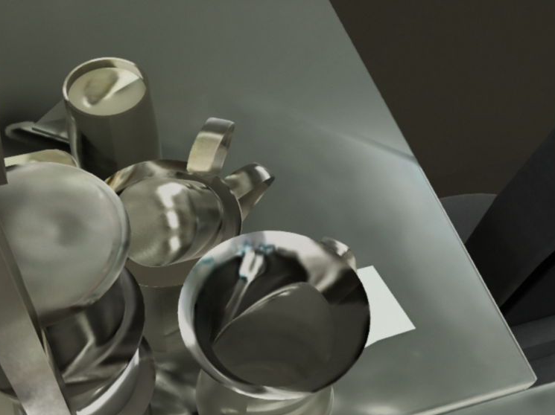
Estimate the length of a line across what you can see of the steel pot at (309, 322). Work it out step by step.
True span ~ 12.5 cm
Opposite edges: (197, 363), (370, 326)
Span in pixels = sqrt((370 - 197)**2 + (363 - 326)**2) = 177 px
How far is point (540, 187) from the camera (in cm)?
101.6
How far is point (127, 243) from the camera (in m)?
0.458
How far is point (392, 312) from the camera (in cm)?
77.1
